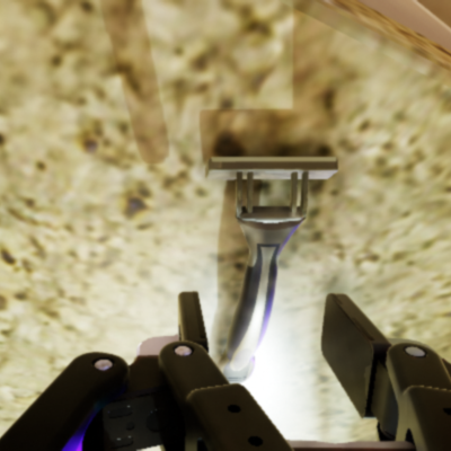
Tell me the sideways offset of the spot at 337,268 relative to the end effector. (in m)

0.035 m to the right.

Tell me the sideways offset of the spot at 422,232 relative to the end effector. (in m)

0.062 m to the right.

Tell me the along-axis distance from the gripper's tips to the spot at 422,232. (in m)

0.021 m.

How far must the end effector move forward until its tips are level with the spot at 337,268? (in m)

0.029 m.

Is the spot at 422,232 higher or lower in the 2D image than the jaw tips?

Higher.

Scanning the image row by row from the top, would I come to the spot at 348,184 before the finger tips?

Yes.

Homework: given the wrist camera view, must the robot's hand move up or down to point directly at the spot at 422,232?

Up.

